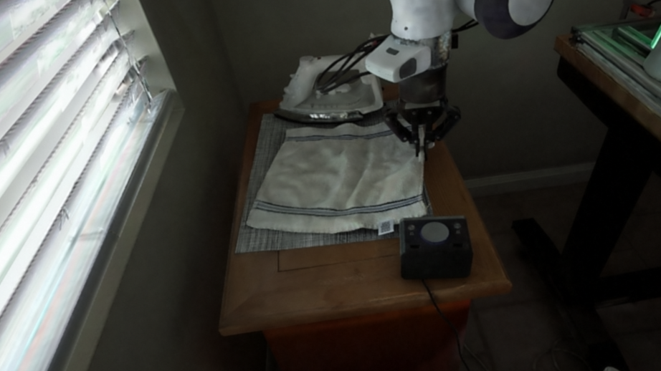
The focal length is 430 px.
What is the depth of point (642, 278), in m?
1.21
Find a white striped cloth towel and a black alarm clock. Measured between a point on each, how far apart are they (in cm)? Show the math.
White striped cloth towel: pixel (294, 197), depth ≈ 76.8 cm
Black alarm clock: pixel (425, 245), depth ≈ 58.5 cm
Difference in the image plane ≈ 23.0 cm
Depth difference = 76.8 - 58.5 = 18.3 cm
Total distance = sqrt(difference in the image plane^2 + depth difference^2) = sqrt(23.0^2 + 18.3^2) = 29.4 cm
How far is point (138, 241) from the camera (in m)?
0.57
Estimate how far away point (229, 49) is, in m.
1.21
